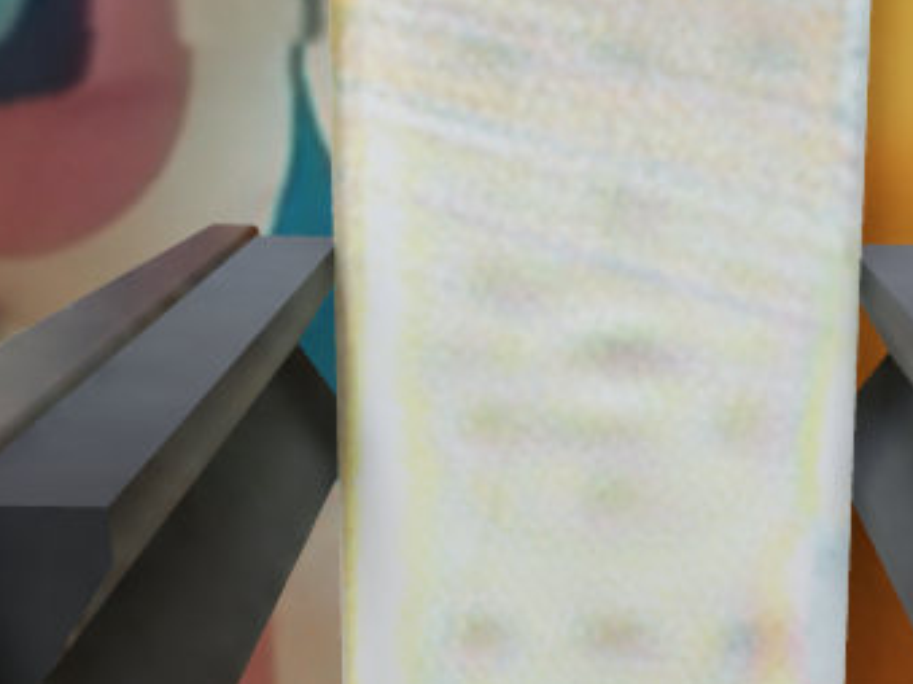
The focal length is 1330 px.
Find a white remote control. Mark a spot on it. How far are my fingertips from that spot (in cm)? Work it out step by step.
Where the fingertips would meet: at (592, 339), depth: about 12.1 cm
White remote control: at (553, 297), depth: about 11.0 cm
Forward = object depth - fingertip depth = 11.0 - 12.1 = -1.1 cm
Right of the fingertips: about -0.4 cm
Down from the fingertips: about -0.2 cm
Distance = sqrt(forward^2 + right^2 + down^2) = sqrt((-1.1)^2 + (-0.4)^2 + (-0.2)^2) = 1.2 cm
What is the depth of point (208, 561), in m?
0.08
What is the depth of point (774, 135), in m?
0.11
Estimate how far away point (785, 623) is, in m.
0.11
